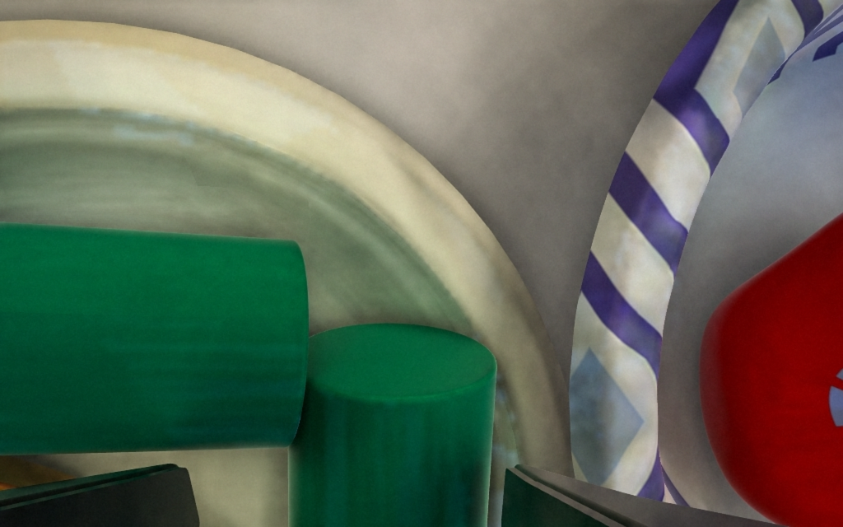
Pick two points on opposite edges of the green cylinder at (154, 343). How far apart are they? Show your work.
Actual size ≈ 2.8 cm
Opposite edges: (154, 231), (154, 451)
Size in pixels = 451 − 231 = 220 px
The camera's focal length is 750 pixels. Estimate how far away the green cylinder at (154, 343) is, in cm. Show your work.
Depth = focal length × actual size ÷ size in pixels = 750 × 2.8 ÷ 220 = 9.5 cm
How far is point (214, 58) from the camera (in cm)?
9.9
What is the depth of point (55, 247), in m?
0.090
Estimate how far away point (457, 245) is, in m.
0.111
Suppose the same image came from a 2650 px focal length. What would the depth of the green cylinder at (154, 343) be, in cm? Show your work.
Depth = focal length × actual size ÷ size in pixels = 2650 × 2.8 ÷ 220 = 33.7 cm
